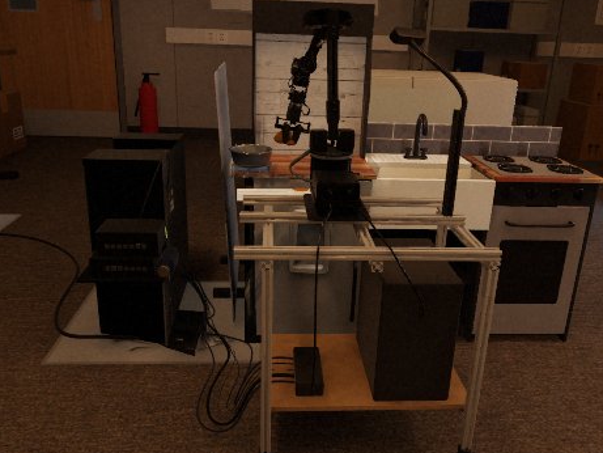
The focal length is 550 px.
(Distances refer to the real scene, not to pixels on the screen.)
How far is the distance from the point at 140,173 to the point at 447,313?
35.97 inches

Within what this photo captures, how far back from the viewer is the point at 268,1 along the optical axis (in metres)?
1.518

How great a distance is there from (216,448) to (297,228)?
58.7 centimetres

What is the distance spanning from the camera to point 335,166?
121.7 centimetres

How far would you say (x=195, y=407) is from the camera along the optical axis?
1368 millimetres

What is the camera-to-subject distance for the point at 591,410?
1396mm

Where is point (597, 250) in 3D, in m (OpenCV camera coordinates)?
(1.326, 0.108, 2.463)

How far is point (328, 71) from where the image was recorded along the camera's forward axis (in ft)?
3.947

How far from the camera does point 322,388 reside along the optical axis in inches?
44.78

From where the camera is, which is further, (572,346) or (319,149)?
(572,346)

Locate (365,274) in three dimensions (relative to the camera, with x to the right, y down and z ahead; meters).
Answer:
(0.143, 0.106, 1.233)

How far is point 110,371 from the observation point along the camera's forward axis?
4.931ft

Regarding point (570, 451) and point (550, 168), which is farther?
point (550, 168)

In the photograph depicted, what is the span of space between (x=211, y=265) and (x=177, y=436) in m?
0.977

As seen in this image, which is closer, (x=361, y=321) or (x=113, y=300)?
(x=361, y=321)

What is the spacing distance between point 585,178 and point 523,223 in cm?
20.2

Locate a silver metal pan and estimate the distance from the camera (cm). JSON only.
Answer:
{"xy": [245, 151], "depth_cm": 154.4}

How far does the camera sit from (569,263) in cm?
161.8
